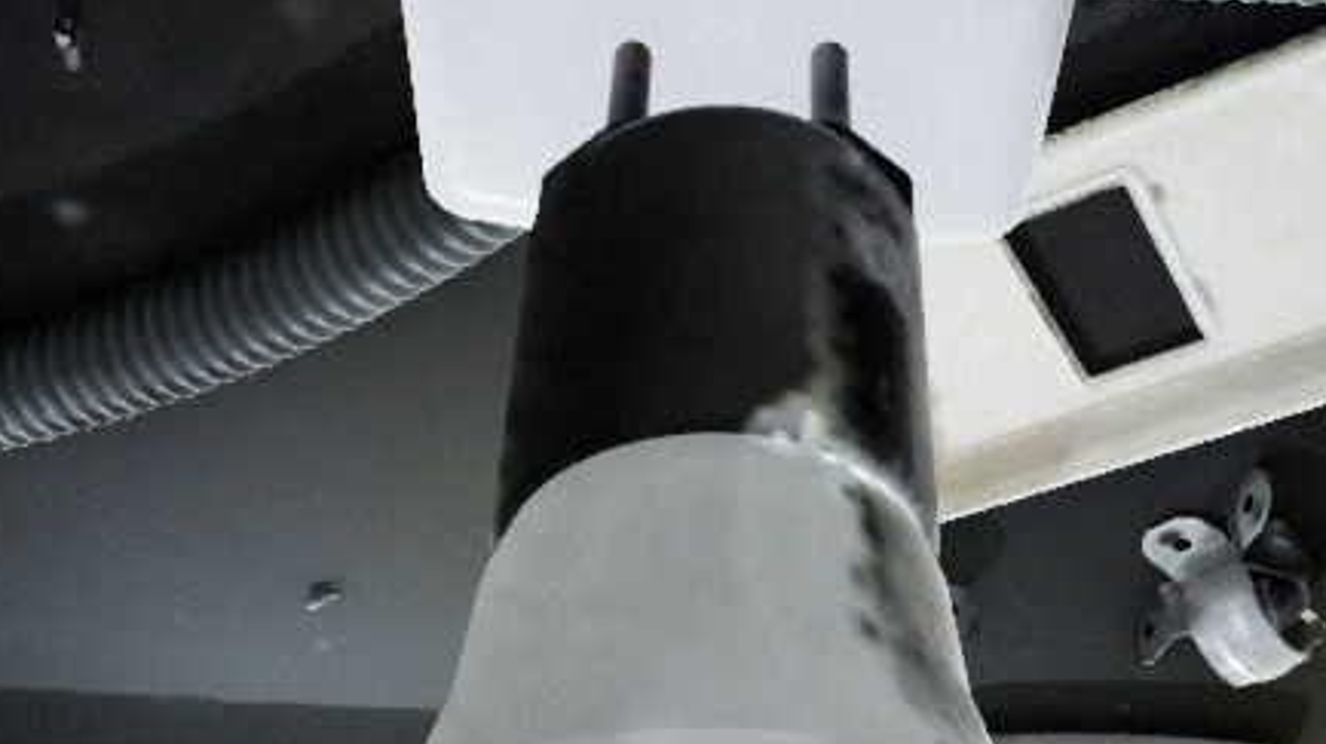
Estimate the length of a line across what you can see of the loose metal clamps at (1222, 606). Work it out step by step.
Physical span ≈ 3.8 cm
Endpoints: (1142, 538), (1291, 664)
Span in pixels = √((1291 − 1142)² + (664 − 538)²) = 195 px
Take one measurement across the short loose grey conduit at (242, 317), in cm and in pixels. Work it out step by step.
Physical span ≈ 2.0 cm
Endpoints: (215, 254), (265, 367)
Span in pixels = √((265 − 215)² + (367 − 254)²) = 124 px
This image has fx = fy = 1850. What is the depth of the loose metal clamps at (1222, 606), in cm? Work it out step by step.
Depth = focal length × physical span ÷ span in pixels = 1850 × 3.8 ÷ 195 = 36.1 cm
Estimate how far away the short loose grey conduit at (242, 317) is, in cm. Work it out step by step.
Depth = focal length × physical span ÷ span in pixels = 1850 × 2.0 ÷ 124 = 29.8 cm
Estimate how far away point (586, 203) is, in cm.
14.5
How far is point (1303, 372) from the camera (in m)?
0.321
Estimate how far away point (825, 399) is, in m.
0.130
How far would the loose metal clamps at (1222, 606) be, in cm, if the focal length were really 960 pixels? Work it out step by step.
Depth = focal length × physical span ÷ span in pixels = 960 × 3.8 ÷ 195 = 18.7 cm
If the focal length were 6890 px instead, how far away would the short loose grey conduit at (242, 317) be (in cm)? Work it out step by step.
Depth = focal length × physical span ÷ span in pixels = 6890 × 2.0 ÷ 124 = 111.1 cm
